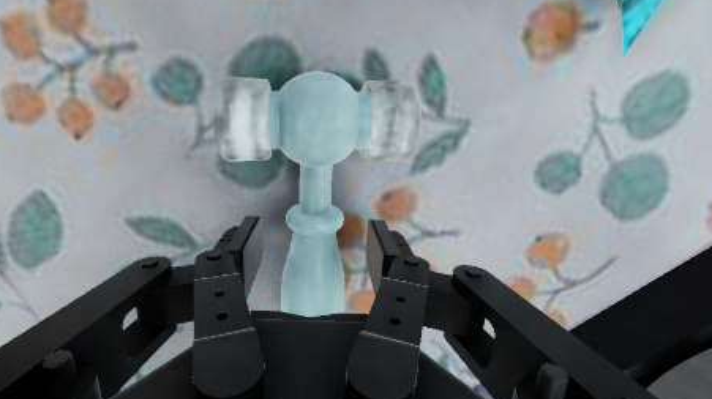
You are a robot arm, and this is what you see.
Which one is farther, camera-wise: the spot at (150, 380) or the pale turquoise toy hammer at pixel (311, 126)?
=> The pale turquoise toy hammer at pixel (311, 126).
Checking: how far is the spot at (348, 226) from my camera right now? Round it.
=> About 7 inches.
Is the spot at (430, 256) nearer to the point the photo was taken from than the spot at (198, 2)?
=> No.
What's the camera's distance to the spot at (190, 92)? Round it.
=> About 6 inches.
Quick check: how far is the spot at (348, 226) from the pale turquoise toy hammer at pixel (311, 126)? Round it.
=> About 3 inches.
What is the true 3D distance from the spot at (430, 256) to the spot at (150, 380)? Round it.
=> About 6 inches.
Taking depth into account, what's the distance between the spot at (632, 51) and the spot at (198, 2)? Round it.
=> About 7 inches.
